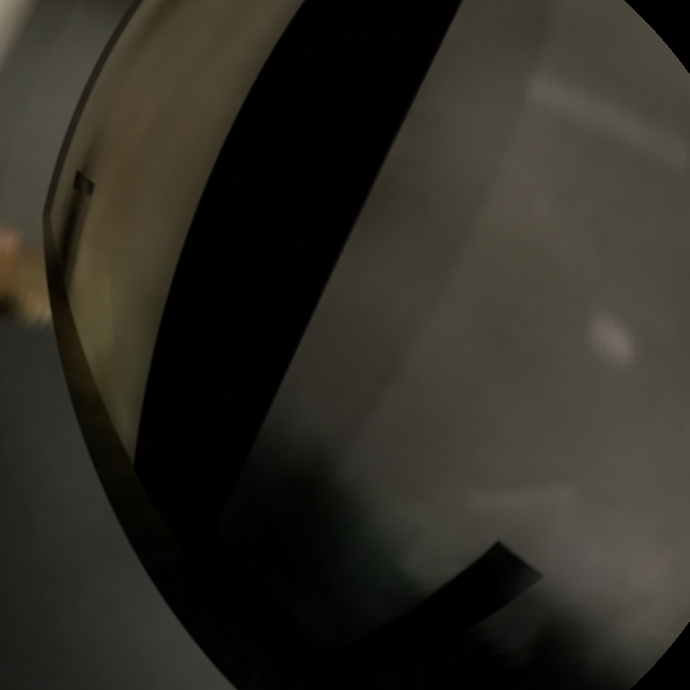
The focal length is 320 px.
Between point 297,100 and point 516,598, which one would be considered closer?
point 516,598

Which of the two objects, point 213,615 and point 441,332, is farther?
point 213,615

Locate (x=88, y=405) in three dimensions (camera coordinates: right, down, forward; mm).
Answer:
(-766, 184, 748)

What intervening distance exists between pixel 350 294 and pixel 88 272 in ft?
3.663

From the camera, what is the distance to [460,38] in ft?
0.801

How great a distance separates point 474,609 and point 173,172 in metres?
0.877

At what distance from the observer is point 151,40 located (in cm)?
82.4

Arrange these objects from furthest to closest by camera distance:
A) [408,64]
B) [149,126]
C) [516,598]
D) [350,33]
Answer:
[149,126] > [350,33] > [408,64] > [516,598]

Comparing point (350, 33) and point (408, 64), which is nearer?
point (408, 64)

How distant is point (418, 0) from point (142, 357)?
2.713 ft

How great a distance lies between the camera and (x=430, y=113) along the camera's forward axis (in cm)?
27.8

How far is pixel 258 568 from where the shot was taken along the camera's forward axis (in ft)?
1.405

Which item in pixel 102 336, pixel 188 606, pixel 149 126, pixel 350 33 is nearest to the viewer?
pixel 350 33

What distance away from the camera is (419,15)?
25.9 cm

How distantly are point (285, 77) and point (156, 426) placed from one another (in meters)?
0.687

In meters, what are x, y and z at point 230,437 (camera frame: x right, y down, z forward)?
(-0.166, 0.136, 0.439)

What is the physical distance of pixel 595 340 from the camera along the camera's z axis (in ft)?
0.705

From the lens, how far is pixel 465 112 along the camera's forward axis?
25.9 centimetres

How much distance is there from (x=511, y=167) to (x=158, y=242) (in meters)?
0.633

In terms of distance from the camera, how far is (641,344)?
0.191 meters

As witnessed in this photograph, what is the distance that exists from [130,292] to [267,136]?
0.512 metres

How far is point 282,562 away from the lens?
398 millimetres

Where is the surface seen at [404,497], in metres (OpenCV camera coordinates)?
(0.064, 0.156, 0.306)
